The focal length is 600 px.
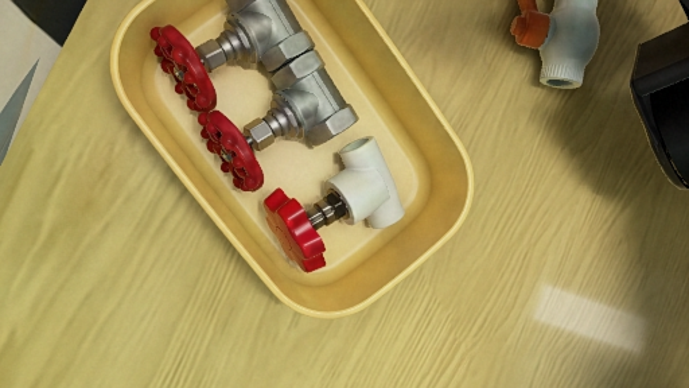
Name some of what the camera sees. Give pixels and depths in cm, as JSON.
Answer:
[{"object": "white plastic ball valve", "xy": [551, 33], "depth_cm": 45.8}, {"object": "steel stop valve", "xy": [272, 30], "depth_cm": 40.9}, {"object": "white plastic stop valve", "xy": [353, 205], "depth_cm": 41.9}]

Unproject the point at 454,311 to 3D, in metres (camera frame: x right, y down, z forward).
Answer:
(0.089, 0.096, 0.486)

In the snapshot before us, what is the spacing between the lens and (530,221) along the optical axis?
0.497 metres

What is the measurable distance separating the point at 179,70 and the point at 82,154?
0.097 m

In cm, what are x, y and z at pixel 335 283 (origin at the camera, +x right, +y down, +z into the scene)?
(-0.7, 6.7, 44.8)

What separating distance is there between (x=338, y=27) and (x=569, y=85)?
19.2 cm

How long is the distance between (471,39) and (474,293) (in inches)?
8.10

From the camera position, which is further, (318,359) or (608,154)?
(608,154)

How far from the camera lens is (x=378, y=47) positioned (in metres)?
0.409

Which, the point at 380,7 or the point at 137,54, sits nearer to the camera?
the point at 137,54

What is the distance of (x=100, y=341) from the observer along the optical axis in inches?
16.94

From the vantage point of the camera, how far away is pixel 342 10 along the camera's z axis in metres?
0.415

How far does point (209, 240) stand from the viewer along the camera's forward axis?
444 millimetres

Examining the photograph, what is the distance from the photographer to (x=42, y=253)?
0.420 meters

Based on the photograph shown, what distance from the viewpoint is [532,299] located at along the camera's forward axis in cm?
50.0

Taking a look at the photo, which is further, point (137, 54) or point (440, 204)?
point (440, 204)

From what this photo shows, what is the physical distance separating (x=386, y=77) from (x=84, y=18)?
21.8cm

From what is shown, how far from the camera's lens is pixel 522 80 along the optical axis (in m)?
0.491
